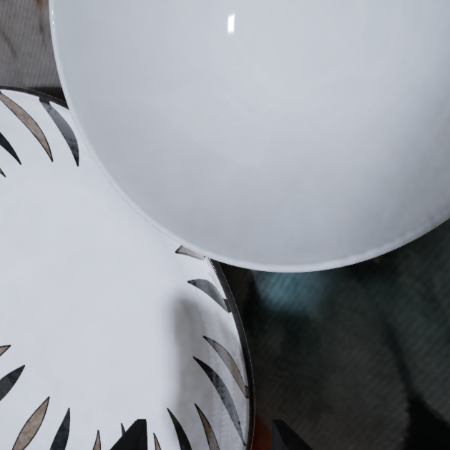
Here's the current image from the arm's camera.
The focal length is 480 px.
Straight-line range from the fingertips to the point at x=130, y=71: 4.4 inches.
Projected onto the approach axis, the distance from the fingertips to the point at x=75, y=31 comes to 0.6 inches.
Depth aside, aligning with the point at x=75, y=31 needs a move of 1.4 inches to the left and 4.6 inches up.
